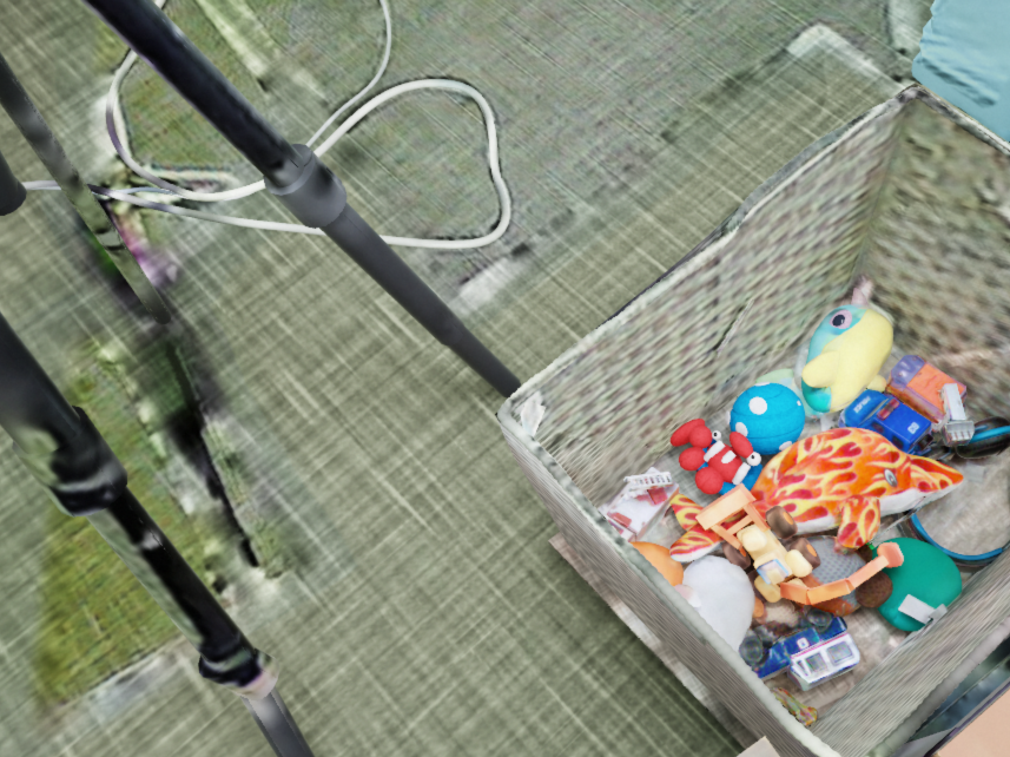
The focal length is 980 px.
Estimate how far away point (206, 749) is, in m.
1.03
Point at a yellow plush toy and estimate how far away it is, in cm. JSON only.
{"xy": [859, 349], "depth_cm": 106.6}
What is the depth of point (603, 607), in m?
1.06
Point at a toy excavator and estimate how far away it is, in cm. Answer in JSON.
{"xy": [767, 583], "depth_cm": 95.4}
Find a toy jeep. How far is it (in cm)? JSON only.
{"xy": [810, 649], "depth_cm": 97.5}
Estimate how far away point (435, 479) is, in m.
1.14
